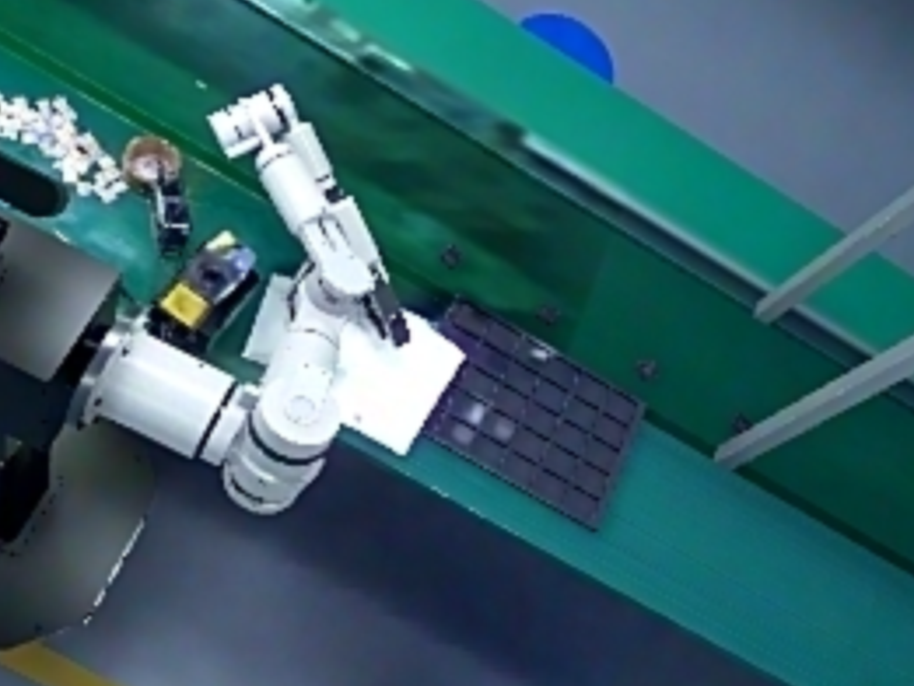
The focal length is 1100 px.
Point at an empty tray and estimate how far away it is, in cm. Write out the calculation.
Location: (492, 393)
Opposite edges: (455, 373), (622, 467)
Size in pixels = √((622 − 455)² + (467 − 373)²) = 192 px
True size ≈ 37.4 cm
Depth = focal length × true size / size in pixels = 1100 × 37.4 / 192 = 214.3 cm
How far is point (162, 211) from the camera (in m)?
1.867
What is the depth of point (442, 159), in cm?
227.6
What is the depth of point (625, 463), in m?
2.160
